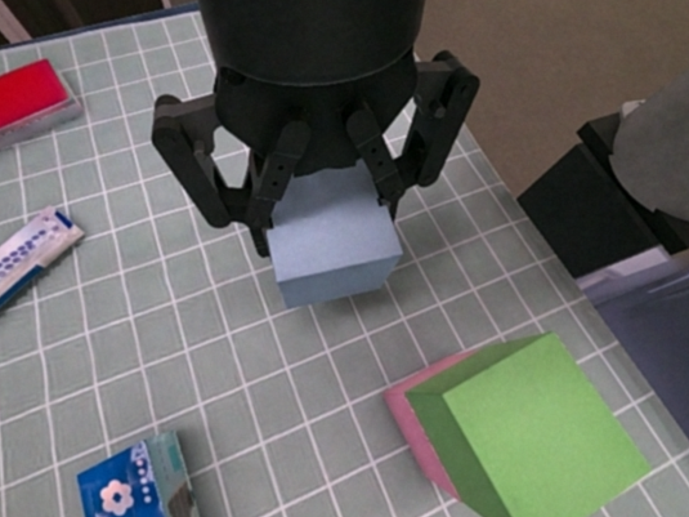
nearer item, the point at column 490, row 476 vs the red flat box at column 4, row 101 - the point at column 490, row 476
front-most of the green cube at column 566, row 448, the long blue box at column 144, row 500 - the green cube
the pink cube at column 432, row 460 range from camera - 0.232 meters
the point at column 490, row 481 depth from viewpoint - 0.154 meters
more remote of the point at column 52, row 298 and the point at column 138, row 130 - the point at column 138, row 130
